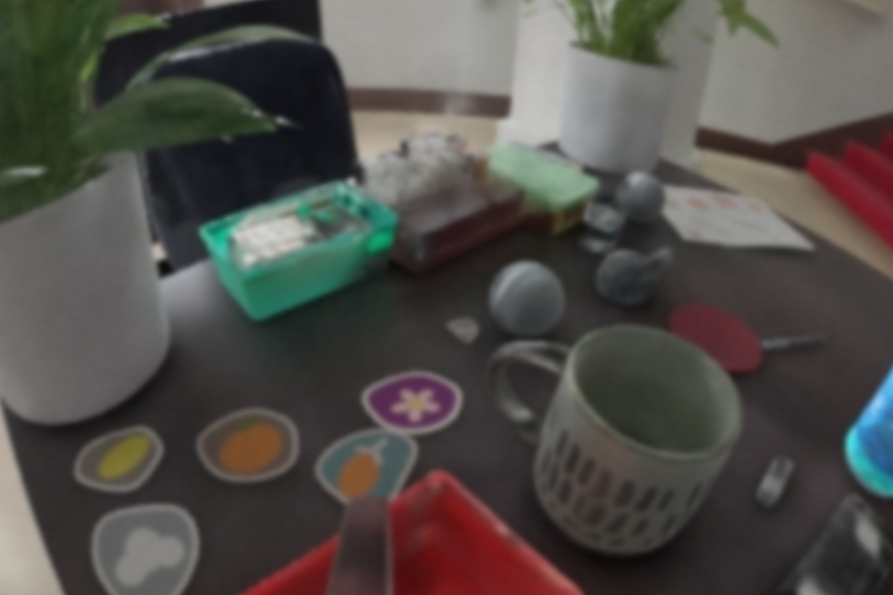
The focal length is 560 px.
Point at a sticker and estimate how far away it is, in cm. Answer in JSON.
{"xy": [369, 476], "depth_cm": 32.2}
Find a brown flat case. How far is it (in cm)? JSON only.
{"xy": [437, 237], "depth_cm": 47.4}
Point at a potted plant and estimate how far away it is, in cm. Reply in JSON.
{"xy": [594, 120], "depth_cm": 64.6}
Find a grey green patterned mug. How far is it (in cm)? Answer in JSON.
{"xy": [623, 459], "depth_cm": 23.1}
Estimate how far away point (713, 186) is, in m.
0.684
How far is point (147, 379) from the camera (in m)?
0.376
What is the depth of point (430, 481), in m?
0.256
